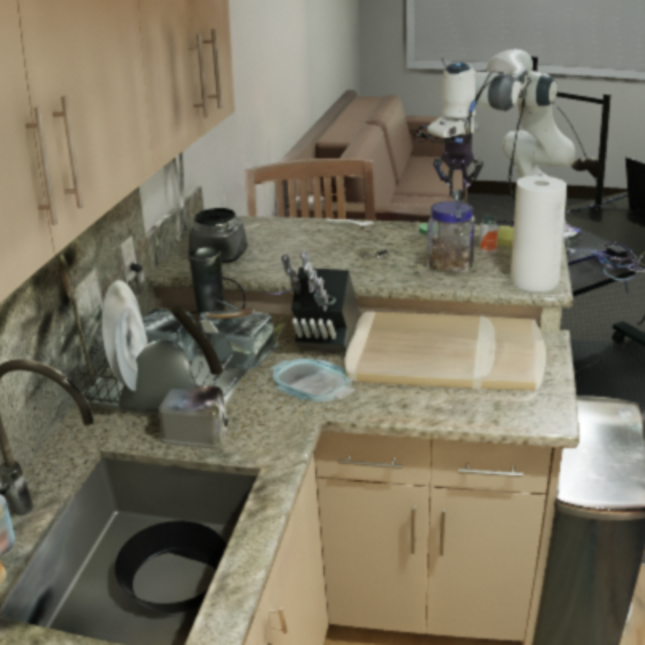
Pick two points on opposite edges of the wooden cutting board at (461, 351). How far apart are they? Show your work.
Real size ~ 49.4 cm
Edges: (349, 346), (545, 355)
Apparent size = sqrt((545 - 349)**2 + (355 - 346)**2) = 196 px
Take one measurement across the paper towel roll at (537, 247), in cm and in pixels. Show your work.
Real size ~ 30.3 cm
Edges: (534, 291), (542, 176)
Apparent size = sqrt((542 - 534)**2 + (291 - 176)**2) = 115 px
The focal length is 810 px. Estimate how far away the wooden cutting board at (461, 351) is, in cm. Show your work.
Depth = focal length * real size / apparent size = 810 * 49.4 / 196 = 204.2 cm
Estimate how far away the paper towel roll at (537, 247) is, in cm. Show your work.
Depth = focal length * real size / apparent size = 810 * 30.3 / 115 = 213.4 cm
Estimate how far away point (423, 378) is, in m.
1.907
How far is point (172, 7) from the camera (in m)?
1.539
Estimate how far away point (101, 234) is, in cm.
194.5
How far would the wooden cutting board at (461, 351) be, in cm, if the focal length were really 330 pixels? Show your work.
Depth = focal length * real size / apparent size = 330 * 49.4 / 196 = 83.2 cm
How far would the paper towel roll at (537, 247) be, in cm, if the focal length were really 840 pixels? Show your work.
Depth = focal length * real size / apparent size = 840 * 30.3 / 115 = 221.3 cm
